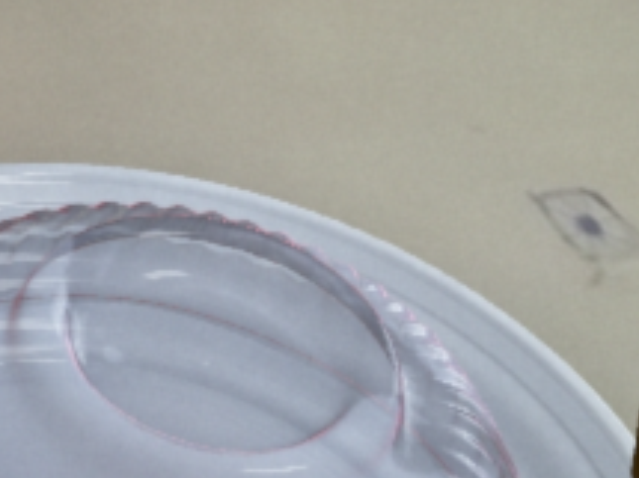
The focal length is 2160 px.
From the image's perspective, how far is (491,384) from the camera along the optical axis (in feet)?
0.93

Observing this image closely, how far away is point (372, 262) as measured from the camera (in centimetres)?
29.4

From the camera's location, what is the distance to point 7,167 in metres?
0.29

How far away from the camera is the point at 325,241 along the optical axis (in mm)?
295

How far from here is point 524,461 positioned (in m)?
0.28

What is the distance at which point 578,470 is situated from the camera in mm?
275

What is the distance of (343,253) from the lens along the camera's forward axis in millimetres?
294
